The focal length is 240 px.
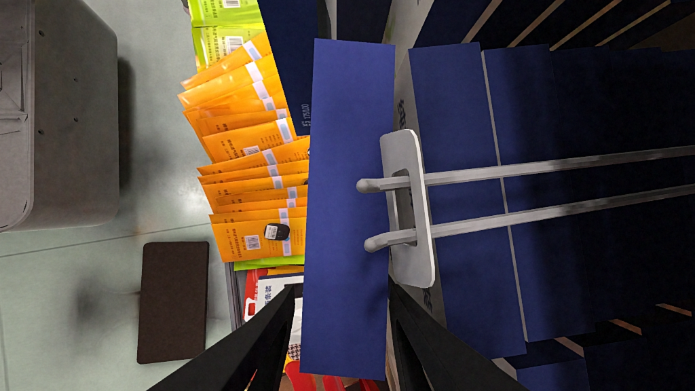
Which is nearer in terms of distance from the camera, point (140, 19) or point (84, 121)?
point (84, 121)

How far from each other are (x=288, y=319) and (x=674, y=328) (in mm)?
181

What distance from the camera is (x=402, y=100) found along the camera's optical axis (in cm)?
11.1

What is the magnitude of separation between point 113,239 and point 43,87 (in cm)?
37.0

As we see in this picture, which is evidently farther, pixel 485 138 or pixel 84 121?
pixel 84 121

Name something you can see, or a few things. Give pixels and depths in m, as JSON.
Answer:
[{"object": "green packet", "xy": [288, 258], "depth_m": 0.516}, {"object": "dark blue box", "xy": [362, 99], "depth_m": 0.090}]

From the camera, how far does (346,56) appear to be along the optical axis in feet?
0.298

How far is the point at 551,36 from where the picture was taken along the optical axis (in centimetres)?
14.8

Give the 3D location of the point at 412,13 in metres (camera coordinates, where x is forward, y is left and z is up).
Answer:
(0.135, -0.037, 0.104)

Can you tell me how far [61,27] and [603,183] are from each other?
79.2cm

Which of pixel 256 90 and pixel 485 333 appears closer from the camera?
pixel 485 333

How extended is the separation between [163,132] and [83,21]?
0.811 feet

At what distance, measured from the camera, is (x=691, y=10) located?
0.140 metres

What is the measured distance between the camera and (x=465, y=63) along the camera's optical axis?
0.096 meters

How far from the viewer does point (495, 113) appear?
102 millimetres

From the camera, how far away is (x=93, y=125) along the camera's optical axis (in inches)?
19.56

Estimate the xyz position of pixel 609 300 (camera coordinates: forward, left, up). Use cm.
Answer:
(10.6, -11.8, -4.7)

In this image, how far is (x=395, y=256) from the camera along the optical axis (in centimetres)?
8.6
